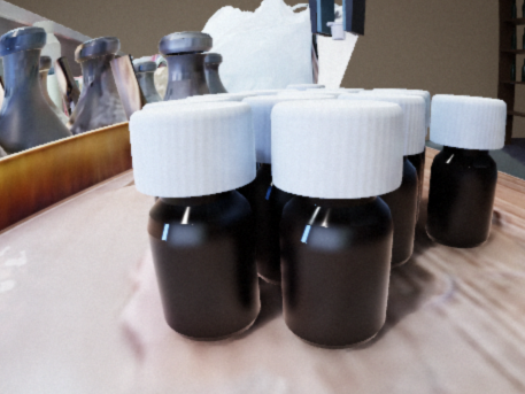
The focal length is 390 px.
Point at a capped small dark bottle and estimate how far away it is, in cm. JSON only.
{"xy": [224, 246], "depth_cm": 7.8}
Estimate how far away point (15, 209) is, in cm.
15.4
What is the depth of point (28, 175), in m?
0.162
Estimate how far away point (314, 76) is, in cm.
51.3
